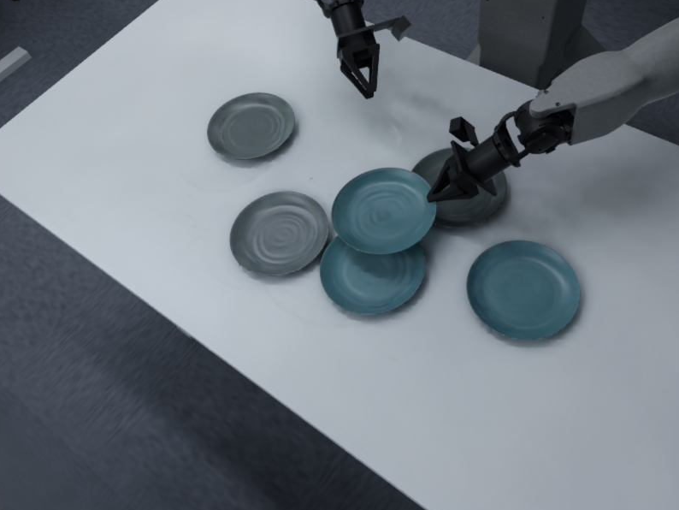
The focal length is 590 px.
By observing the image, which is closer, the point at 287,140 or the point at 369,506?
the point at 287,140

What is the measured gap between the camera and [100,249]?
115.4 cm

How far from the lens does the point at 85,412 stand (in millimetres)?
1813

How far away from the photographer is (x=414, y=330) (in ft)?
3.172

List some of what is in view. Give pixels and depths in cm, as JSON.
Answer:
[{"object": "teal plate", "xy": [362, 218], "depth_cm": 104.1}, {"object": "grey plate", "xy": [287, 222], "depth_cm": 111.3}]

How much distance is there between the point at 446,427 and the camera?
878 millimetres

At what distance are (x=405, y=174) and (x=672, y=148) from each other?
50.5 centimetres

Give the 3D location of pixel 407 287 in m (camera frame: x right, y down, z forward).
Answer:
(0.116, 0.055, 1.001)

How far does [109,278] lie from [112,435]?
54.9 cm

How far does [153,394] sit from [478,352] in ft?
3.950

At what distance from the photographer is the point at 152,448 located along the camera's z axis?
5.643ft

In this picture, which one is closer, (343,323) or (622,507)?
(622,507)

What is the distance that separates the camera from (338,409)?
3.016 feet

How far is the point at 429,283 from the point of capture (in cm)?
100.7

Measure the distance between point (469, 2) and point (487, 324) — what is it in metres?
1.999

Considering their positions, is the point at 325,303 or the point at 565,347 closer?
the point at 565,347

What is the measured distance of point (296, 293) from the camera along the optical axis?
3.406 feet

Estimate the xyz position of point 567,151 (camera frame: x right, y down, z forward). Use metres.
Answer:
(0.434, -0.198, 1.106)
